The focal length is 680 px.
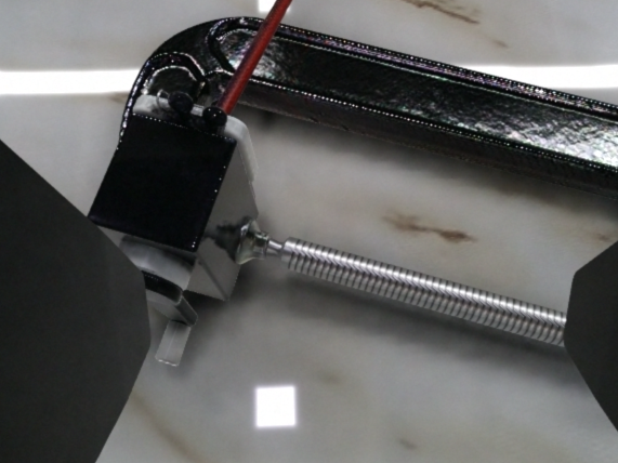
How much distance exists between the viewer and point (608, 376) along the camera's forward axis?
8.2cm

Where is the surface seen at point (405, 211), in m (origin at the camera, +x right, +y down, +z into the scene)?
(0.048, -0.010, 0.336)

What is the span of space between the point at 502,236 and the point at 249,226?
124 mm

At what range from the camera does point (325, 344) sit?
311 mm

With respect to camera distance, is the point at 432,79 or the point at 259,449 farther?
the point at 432,79

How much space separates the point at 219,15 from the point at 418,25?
0.373ft

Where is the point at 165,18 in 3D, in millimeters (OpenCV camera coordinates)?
(-82, -121, 387)

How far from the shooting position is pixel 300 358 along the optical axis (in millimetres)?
309

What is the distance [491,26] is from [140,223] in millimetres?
241

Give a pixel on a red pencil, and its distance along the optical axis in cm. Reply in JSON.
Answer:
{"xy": [267, 32], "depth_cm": 32.4}

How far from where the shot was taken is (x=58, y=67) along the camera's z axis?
37.5cm

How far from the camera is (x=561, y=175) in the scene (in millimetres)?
331

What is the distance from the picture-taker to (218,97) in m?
0.360

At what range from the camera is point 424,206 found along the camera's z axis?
0.337 meters

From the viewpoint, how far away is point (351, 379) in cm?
30.4

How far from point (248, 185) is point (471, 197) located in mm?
117

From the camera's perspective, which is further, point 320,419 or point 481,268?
point 481,268

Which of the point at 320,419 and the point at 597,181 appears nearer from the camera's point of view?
the point at 320,419
